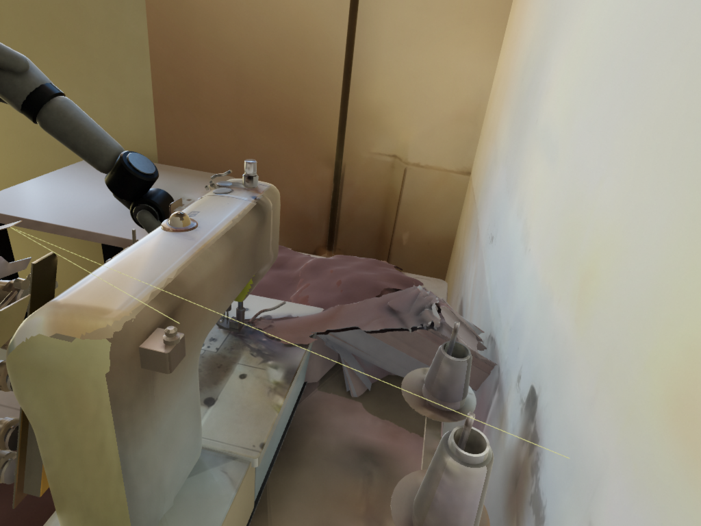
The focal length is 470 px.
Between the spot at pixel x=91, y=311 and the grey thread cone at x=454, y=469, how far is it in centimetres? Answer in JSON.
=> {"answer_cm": 28.6}
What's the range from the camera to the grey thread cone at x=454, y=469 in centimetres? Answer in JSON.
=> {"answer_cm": 33.2}
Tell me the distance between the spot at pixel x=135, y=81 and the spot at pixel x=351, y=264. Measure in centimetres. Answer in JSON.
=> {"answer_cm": 109.0}
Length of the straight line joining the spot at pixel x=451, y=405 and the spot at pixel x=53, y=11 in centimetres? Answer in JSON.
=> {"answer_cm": 179.0}
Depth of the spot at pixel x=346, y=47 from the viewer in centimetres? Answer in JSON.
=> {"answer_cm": 140.0}
